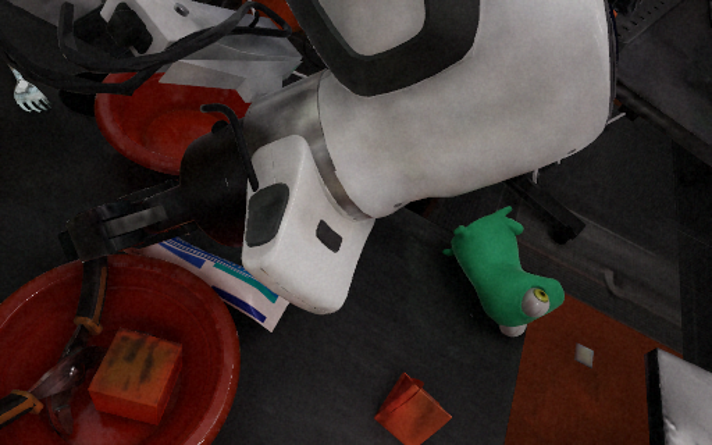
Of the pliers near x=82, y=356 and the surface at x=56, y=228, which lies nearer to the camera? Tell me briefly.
the pliers near x=82, y=356
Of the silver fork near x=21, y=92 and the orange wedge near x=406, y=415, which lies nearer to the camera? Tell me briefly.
the orange wedge
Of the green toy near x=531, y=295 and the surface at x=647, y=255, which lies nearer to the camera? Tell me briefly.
the green toy near x=531, y=295
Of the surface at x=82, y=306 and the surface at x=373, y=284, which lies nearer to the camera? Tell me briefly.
the surface at x=82, y=306
